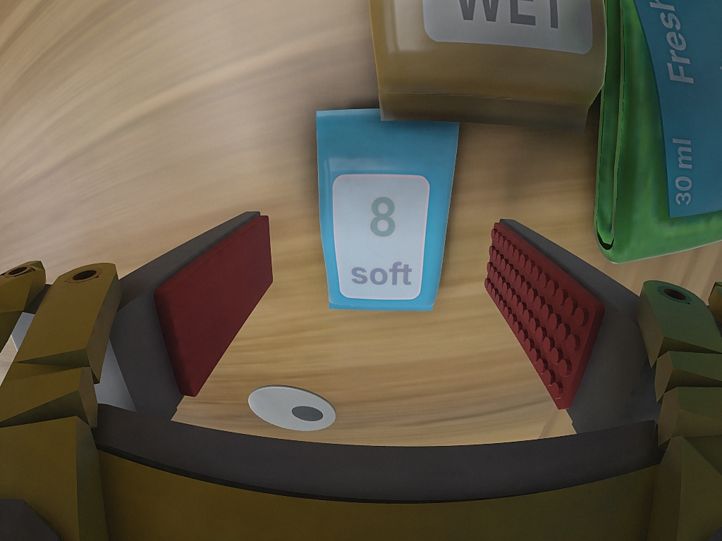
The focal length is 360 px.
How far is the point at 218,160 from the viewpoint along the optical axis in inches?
5.28

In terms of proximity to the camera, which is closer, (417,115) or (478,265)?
(417,115)

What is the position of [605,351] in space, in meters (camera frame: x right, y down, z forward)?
(0.038, 0.013, 0.045)

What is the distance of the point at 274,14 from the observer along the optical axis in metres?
0.10

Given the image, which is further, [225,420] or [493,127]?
[225,420]

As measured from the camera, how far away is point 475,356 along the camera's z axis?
0.20 meters

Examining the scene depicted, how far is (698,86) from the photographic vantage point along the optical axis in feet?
0.22

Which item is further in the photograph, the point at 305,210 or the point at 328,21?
the point at 305,210

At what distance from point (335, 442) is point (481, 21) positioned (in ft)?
1.01

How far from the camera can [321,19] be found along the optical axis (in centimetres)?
9.9

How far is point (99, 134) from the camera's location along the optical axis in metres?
0.12

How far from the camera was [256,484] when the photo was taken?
0.067 ft

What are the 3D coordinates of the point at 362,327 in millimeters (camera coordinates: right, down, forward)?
(1, 31, 190)

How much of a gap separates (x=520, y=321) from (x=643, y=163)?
0.08 metres

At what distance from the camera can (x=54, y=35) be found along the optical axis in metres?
0.09

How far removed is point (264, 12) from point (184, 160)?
0.07 metres

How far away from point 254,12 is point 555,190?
0.449 ft
